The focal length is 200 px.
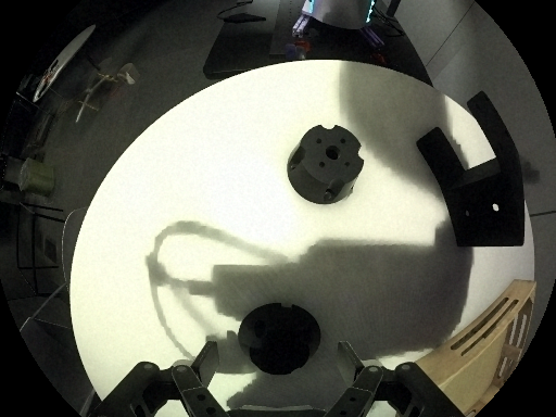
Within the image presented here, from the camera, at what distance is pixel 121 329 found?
14.5 cm

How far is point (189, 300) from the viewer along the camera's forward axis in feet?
0.50

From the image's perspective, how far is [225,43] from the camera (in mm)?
370

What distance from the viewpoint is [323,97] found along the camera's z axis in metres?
0.18

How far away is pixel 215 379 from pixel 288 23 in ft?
2.34

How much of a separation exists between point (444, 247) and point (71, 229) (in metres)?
1.01

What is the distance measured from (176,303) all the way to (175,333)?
35 millimetres

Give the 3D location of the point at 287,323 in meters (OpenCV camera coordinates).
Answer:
(0.007, 0.087, 0.133)

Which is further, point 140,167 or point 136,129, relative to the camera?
point 136,129

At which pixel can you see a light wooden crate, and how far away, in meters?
[444,355], 0.119 meters

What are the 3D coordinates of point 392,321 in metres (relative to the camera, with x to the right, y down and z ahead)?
(0.111, 0.110, 0.147)

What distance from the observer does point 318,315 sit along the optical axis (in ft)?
0.49

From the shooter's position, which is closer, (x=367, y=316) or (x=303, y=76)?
(x=367, y=316)

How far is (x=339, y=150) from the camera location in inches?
5.20

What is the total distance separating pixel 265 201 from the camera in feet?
0.54

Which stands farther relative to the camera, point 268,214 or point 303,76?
point 303,76

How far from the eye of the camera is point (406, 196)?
0.539 feet

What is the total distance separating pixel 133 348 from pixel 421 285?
0.32 meters
